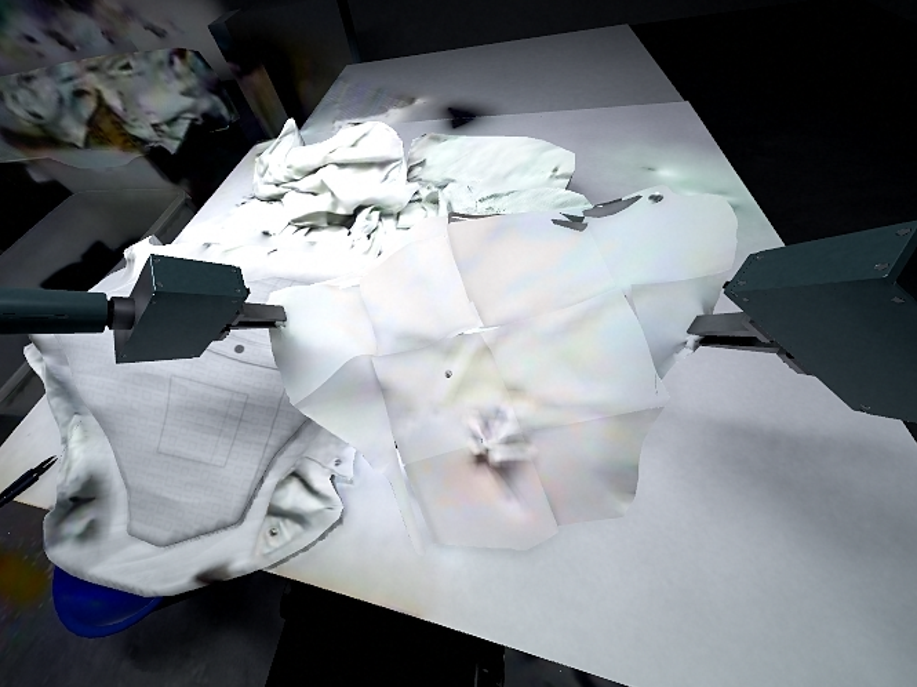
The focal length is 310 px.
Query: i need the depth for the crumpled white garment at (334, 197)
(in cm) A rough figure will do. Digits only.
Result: 73
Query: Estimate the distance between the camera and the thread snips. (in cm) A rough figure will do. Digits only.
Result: 59
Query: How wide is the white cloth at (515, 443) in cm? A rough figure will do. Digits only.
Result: 49
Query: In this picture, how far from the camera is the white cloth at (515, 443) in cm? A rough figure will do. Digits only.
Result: 40
